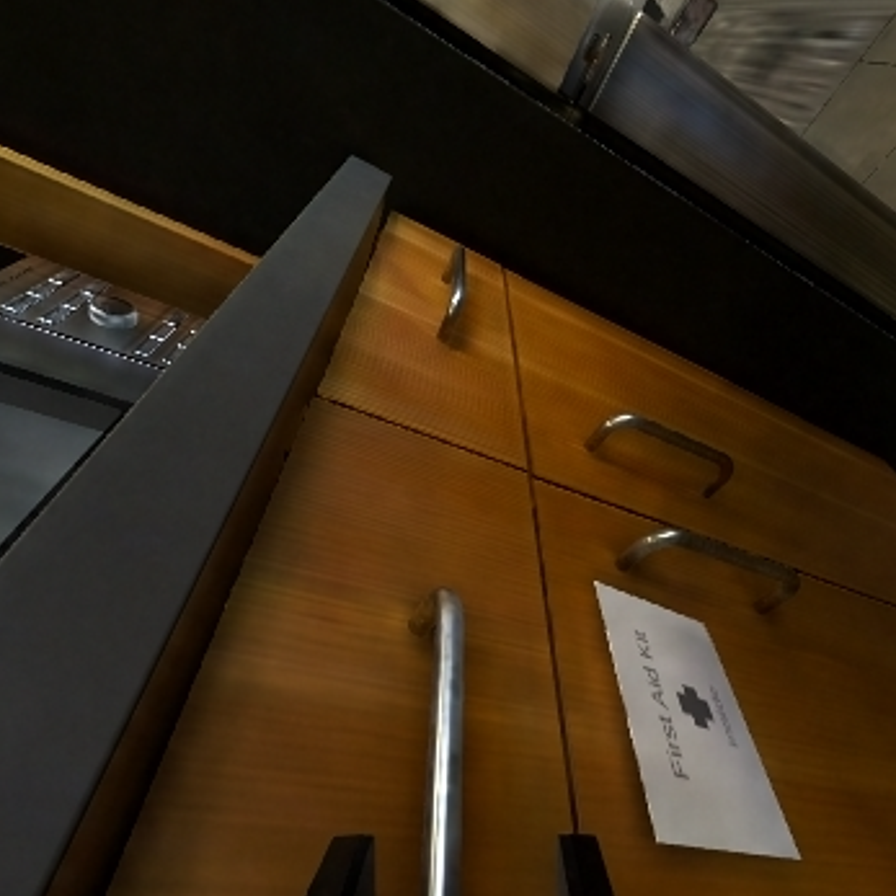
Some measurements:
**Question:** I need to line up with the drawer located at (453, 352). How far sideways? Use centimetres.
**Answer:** Left 1.3 centimetres.

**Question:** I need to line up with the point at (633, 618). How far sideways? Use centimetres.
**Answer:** Right 7.0 centimetres.

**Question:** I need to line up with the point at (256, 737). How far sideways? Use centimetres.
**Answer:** Left 5.4 centimetres.

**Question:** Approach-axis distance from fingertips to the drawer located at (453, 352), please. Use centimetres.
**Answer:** 21.8 centimetres.

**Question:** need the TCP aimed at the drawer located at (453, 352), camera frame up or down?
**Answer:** Up.

